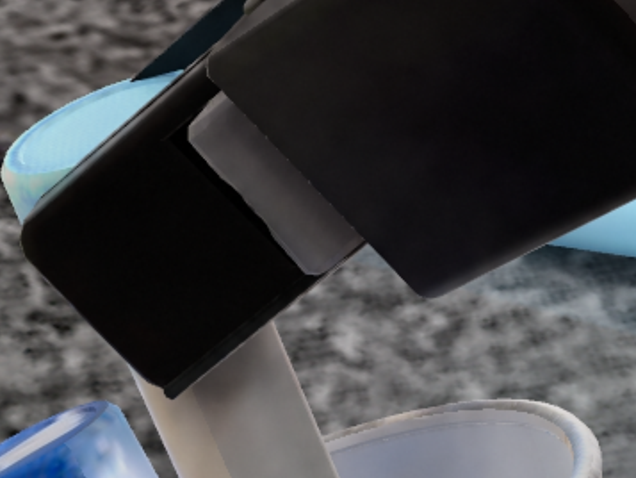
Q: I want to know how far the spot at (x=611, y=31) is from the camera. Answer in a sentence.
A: The camera is 0.320 meters from the spot at (x=611, y=31).
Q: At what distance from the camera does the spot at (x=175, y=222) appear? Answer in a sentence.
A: It's about 0.402 meters away.
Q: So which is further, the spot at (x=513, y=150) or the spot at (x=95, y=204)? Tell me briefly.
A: The spot at (x=95, y=204).
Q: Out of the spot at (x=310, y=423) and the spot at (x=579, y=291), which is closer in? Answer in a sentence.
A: It's the spot at (x=310, y=423).
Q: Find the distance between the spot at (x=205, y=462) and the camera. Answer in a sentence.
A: The spot at (x=205, y=462) sits about 0.424 meters away.
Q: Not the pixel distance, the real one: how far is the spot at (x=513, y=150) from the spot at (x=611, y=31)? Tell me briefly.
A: Roughly 0.023 meters in a straight line.
